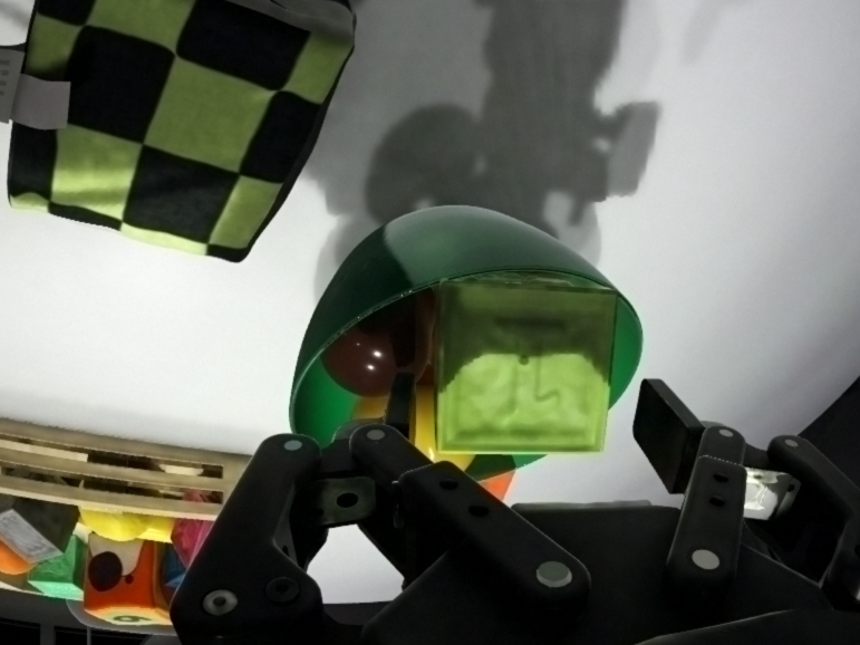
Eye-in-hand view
gripper has to go left to reach the wooden box at pixel (172, 470)? (yes/no)
Answer: Yes
How big is the sideways gap from the hand to the spot at pixel (124, 358), and which way in meters? Number only. Count left as positive.
Answer: +0.211
Figure out if the end effector must move up or down in its own image frame to point at the wooden box at pixel (172, 470).
Answer: down
Estimate the sideways and vertical offset of the spot at pixel (368, 67) from the gripper's line of sight. Measure in meters. Number only. Use signs: + is left and down.
Answer: [+0.057, -0.113]
How much more forward travel do the fingers need to be level with the wooden box at pixel (172, 470) in meters? Number only.
Answer: 0.135
Teleop check — nudging the hand 0.08 m forward, would it still be short of the spot at pixel (807, 121)? (yes/no)
Answer: Yes
